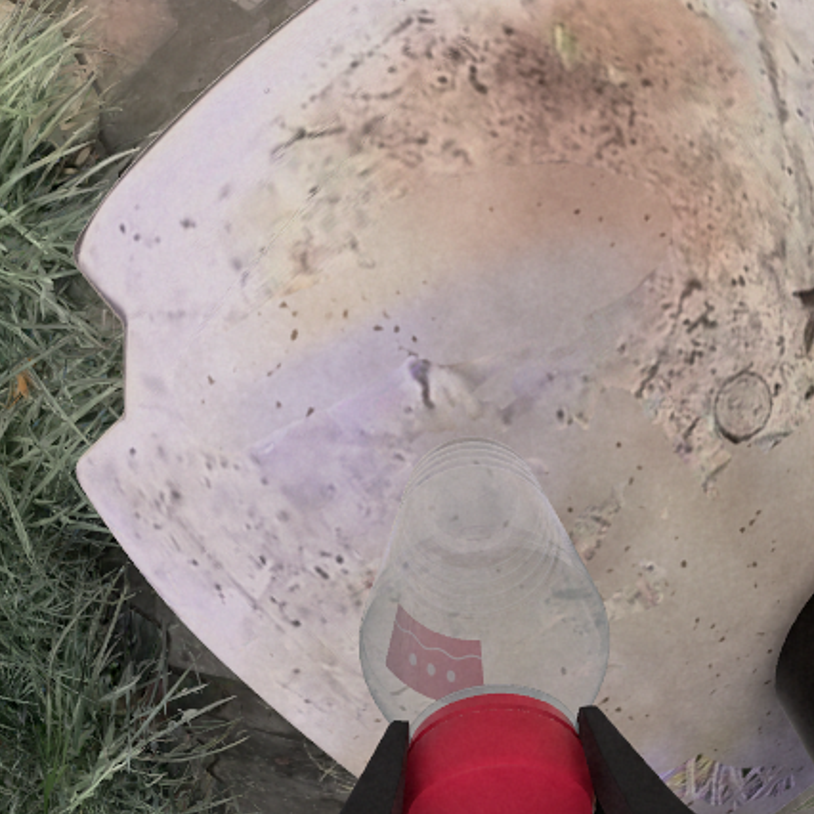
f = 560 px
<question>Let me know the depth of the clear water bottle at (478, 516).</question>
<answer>13.6 cm</answer>
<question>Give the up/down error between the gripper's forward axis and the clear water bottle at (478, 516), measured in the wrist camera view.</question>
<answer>up: 1.5 cm</answer>
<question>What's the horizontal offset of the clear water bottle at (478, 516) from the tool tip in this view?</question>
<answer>left: 0.1 cm</answer>
